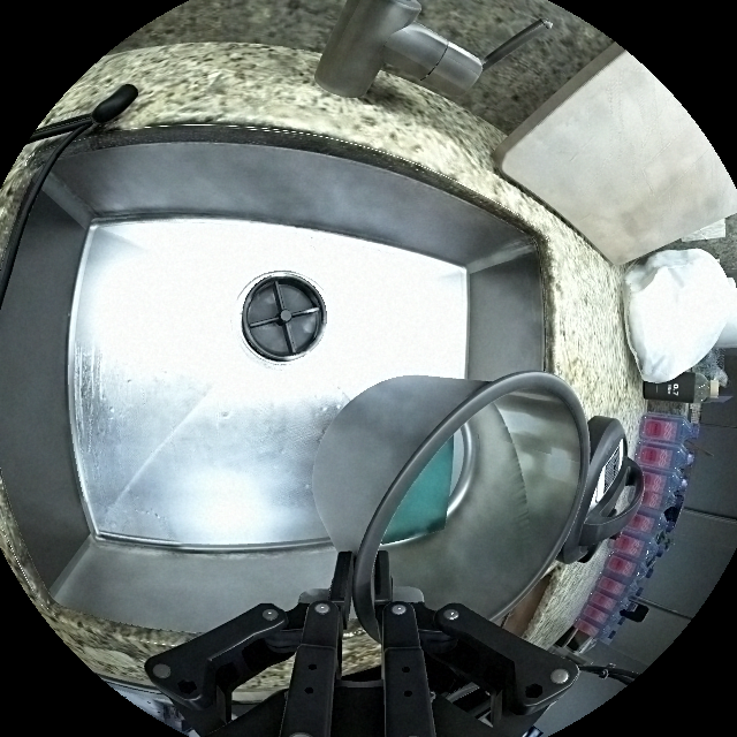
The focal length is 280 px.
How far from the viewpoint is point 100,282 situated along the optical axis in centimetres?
20.1

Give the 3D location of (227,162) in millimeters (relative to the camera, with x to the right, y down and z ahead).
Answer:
(-113, -165, 164)

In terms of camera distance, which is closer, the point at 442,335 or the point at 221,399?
the point at 221,399

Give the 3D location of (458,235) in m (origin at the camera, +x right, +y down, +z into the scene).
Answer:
(0.108, -0.159, 0.300)

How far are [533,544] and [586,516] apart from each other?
0.134 meters

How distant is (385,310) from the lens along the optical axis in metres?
0.344

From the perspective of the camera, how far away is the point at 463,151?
20.1 cm

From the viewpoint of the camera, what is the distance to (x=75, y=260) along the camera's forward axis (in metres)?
0.172

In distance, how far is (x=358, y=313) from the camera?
331 millimetres

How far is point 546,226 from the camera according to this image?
0.829ft

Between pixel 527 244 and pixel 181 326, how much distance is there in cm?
40.8

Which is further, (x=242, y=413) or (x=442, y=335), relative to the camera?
(x=442, y=335)

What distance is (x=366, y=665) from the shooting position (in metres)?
0.175

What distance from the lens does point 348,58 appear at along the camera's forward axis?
11.1 centimetres

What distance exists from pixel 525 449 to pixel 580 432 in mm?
68

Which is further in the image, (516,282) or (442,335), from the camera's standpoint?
(442,335)

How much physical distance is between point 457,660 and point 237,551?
11.70 inches
